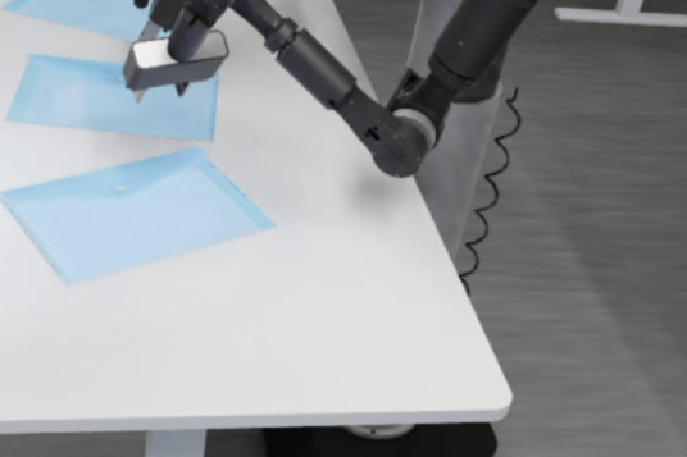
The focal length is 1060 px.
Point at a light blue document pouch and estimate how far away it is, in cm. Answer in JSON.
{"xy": [82, 241], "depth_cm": 148.2}
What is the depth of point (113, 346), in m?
1.325
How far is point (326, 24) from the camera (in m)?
2.130
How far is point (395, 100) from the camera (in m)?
1.523
